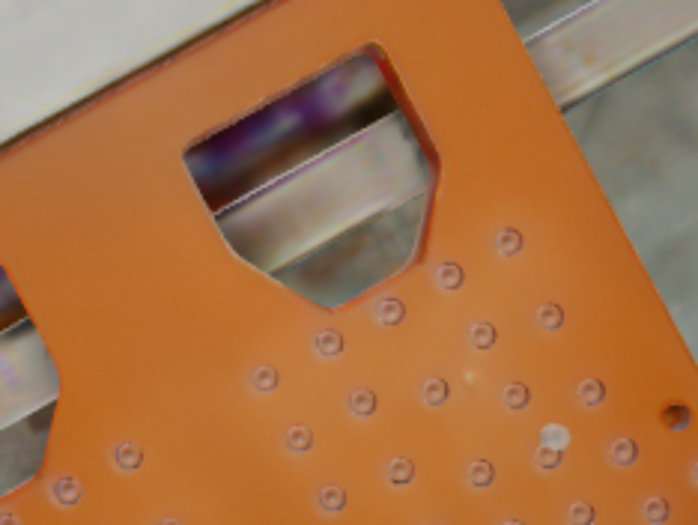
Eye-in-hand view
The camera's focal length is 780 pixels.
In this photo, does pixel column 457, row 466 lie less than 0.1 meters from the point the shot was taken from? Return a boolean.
False
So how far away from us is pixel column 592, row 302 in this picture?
0.233 meters.
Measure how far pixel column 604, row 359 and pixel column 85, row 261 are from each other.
0.145 meters.
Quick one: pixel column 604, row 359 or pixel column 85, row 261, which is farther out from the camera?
Pixel column 604, row 359.
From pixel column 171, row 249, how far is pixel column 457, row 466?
0.098 meters.
